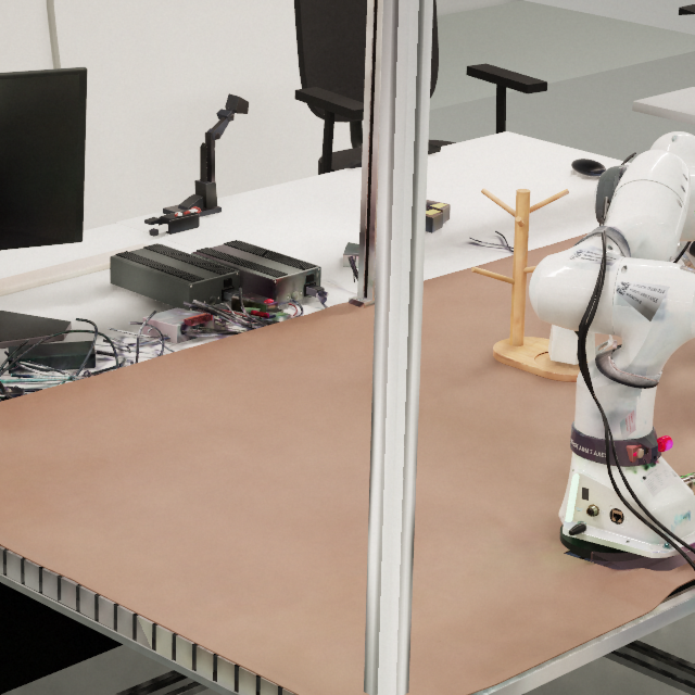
> At what distance from the camera does the wooden rack located at <532, 358> appear? Use feet.
13.5
> The spot at <251, 366> or the spot at <584, 583>: which one is farther away from the camera?
spot at <251, 366>
> Depth estimate for the spot at <237, 400>, please. Use feet.
12.8
> I'd like the distance from the camera to the spot at <206, 325>. Use feet.
13.9
> What's the depth of the spot at <666, 277> in this frame? Use feet.
10.6
> Could you estimate how far the spot at <191, 422> is from the camera? Use feet.
12.5
